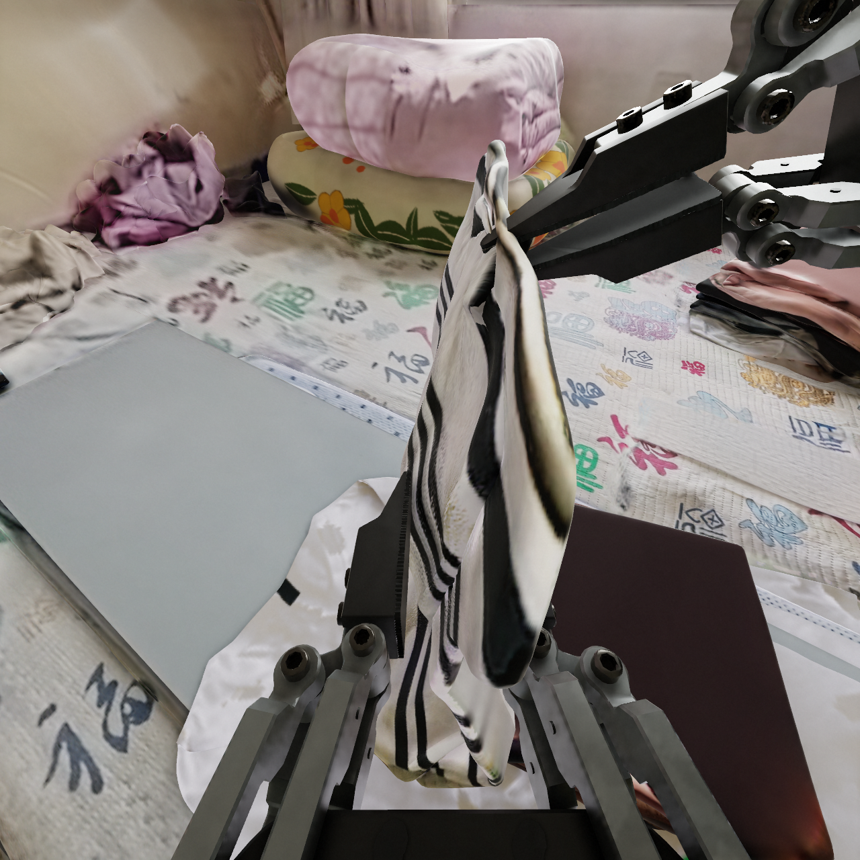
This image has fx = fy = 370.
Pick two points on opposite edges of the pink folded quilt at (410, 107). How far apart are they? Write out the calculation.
Physical size ≈ 72.3 cm
Opposite edges: (291, 104), (559, 111)
Size in the image = √((559 - 291)² + (111 - 104)²) = 268 px
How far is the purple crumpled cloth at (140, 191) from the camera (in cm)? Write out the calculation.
Physical size ≈ 42.2 cm
Opposite edges: (79, 209), (218, 169)
Size in the image = √((218 - 79)² + (209 - 169)²) = 145 px
Distance from the camera = focal length · physical size / size in the image = 370 · 42.2 / 145 = 107.7 cm
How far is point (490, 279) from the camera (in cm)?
10.8
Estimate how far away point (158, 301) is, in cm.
90.2
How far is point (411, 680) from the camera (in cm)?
23.7
